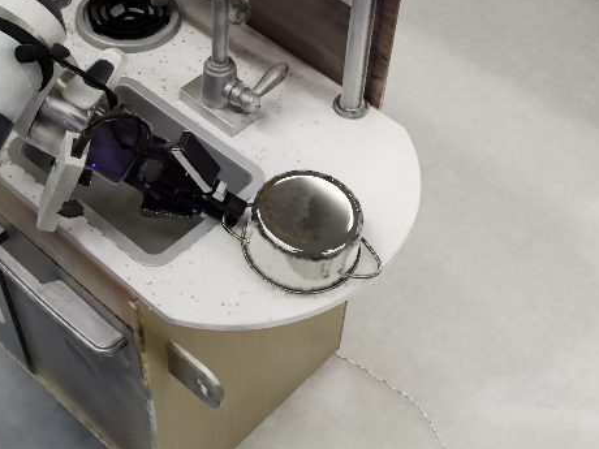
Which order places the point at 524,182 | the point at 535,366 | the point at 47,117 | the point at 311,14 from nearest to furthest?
the point at 47,117
the point at 311,14
the point at 535,366
the point at 524,182

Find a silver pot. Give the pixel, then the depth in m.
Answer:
(296, 236), 0.943 m

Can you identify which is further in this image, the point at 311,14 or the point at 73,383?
the point at 73,383

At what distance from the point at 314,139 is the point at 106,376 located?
0.42m

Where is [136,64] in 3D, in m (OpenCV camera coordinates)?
(-0.204, -0.200, 1.187)

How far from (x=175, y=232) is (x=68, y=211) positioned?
0.21 m

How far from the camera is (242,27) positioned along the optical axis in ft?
4.08

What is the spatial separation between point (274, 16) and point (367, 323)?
64.0cm

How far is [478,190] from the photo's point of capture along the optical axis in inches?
72.75

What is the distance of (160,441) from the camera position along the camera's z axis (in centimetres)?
123.1

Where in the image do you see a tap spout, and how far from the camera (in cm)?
(219, 22), 103.7 cm

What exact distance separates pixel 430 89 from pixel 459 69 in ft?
0.32

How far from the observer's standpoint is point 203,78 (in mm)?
1099

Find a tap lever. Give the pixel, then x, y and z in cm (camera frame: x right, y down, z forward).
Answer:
(244, 98), at (-6.3, -14.5, 108.8)

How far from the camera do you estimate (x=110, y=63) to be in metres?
0.95

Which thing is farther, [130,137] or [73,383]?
[73,383]

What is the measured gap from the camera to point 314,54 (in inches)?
46.56

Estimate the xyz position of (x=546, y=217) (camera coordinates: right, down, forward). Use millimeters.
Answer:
(478, -13, 1813)

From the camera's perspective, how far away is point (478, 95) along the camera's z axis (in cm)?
201.9

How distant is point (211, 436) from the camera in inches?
53.81
